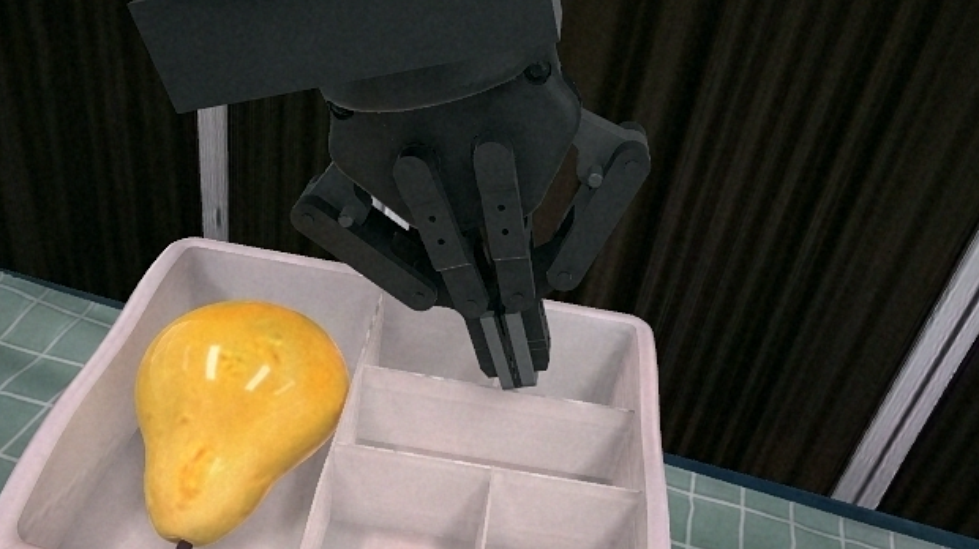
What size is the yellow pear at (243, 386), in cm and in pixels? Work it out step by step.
Real size ≈ 8.0 cm
Edges: (143, 484), (311, 320)
Size in pixels = √((311 − 143)² + (484 − 320)²) = 235 px
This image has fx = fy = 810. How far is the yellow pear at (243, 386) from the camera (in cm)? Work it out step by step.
Depth = focal length × real size ÷ size in pixels = 810 × 8.0 ÷ 235 = 27.6 cm
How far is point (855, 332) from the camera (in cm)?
74.1
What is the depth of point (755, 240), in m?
0.697
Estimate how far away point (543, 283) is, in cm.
29.1
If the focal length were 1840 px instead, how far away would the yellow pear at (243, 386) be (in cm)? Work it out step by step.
Depth = focal length × real size ÷ size in pixels = 1840 × 8.0 ÷ 235 = 62.6 cm
